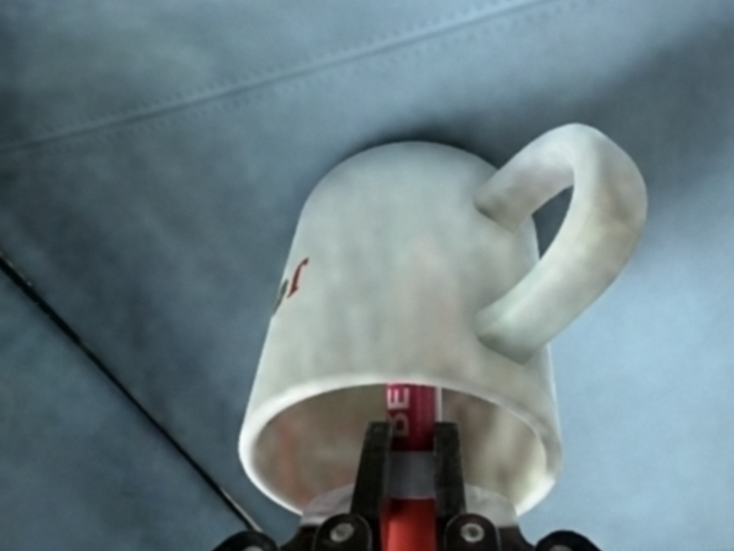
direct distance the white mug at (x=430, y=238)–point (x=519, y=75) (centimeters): 6.4
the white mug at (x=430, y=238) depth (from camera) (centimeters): 14.2
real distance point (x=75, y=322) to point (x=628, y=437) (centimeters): 30.3
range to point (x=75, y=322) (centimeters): 28.0
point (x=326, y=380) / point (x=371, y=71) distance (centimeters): 10.3
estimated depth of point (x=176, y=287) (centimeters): 24.7
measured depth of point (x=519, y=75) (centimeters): 15.9
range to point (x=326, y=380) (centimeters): 11.6
